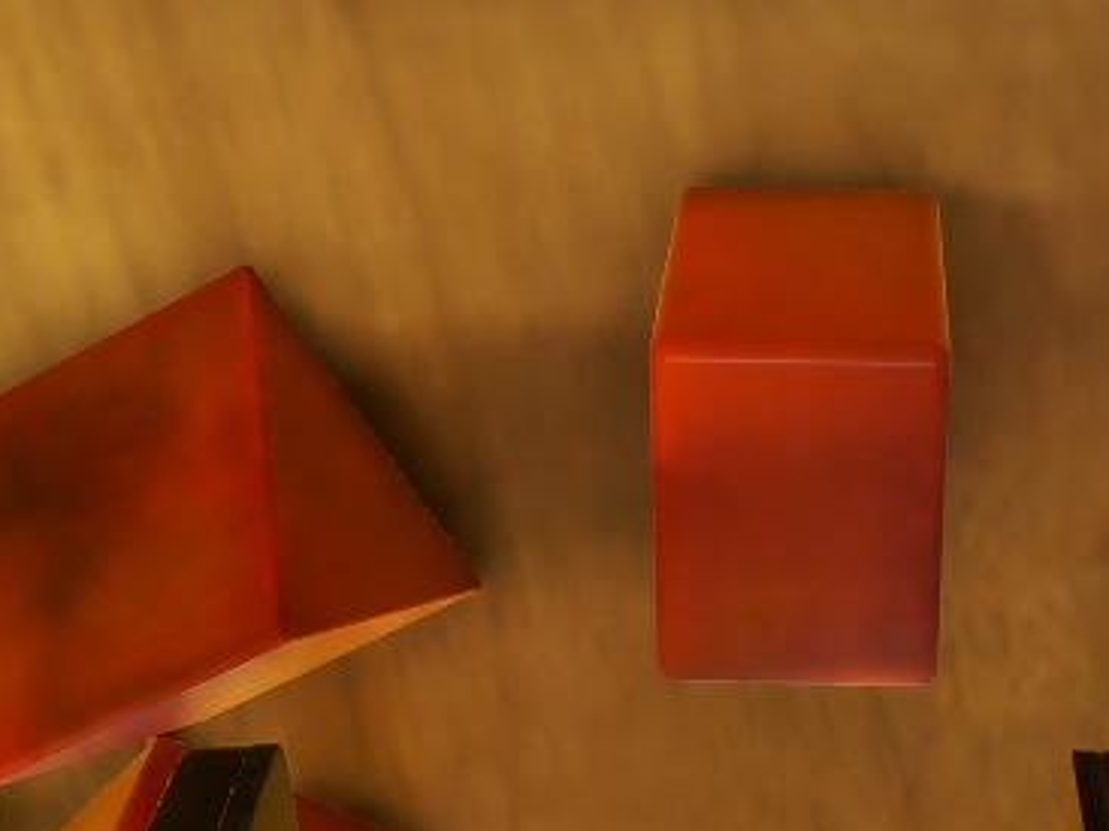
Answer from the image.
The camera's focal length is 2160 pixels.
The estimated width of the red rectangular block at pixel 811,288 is 3 cm.
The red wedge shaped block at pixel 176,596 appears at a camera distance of 21 cm.
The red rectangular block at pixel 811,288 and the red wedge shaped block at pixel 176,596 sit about 7 cm from each other.
